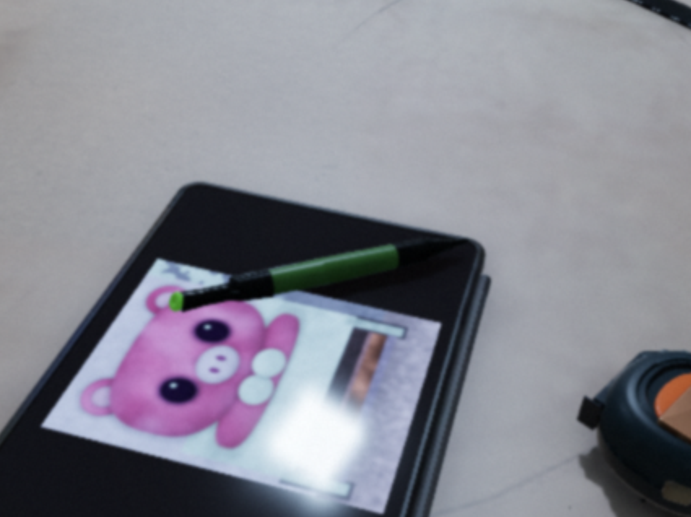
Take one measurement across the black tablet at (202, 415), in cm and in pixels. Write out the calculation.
Real span ≈ 17.1 cm
Edges: (45, 371), (437, 483)
Apparent span = √((437 − 45)² + (483 − 371)²) = 408 px
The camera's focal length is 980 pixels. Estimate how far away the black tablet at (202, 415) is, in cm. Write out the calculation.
Distance from the camera = focal length × real span ÷ apparent span = 980 × 17.1 ÷ 408 = 41.1 cm
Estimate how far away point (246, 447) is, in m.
0.395
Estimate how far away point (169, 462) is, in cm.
38.7
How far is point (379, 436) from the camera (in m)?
0.405
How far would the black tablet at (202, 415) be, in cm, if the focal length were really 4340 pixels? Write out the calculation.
Distance from the camera = focal length × real span ÷ apparent span = 4340 × 17.1 ÷ 408 = 181.9 cm
